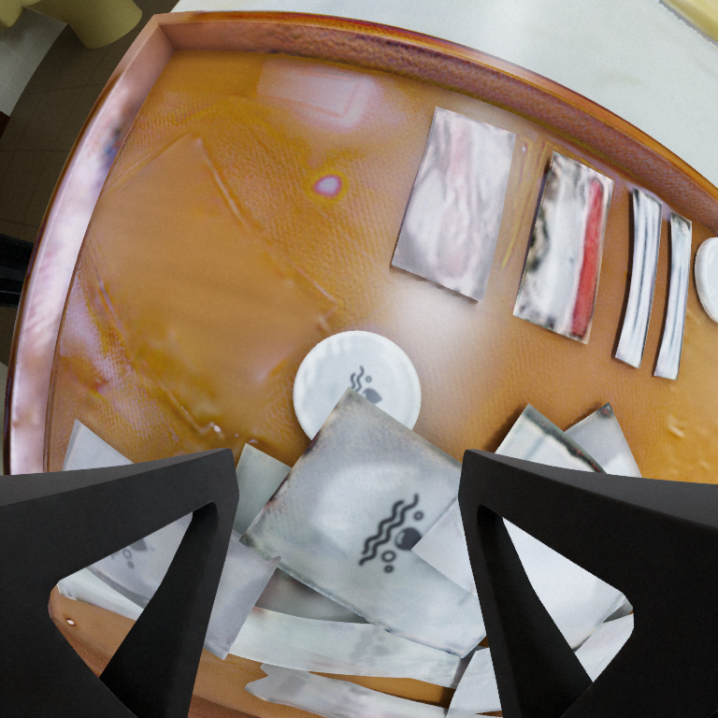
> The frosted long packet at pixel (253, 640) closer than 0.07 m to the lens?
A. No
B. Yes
A
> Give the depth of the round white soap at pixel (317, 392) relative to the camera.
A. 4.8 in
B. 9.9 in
A
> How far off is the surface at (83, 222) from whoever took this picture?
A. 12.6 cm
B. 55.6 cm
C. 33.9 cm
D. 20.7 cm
A
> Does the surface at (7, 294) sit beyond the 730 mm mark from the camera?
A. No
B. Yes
A
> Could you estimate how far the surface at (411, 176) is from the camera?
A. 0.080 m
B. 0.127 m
B
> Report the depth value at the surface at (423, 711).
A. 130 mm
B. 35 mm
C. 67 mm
A
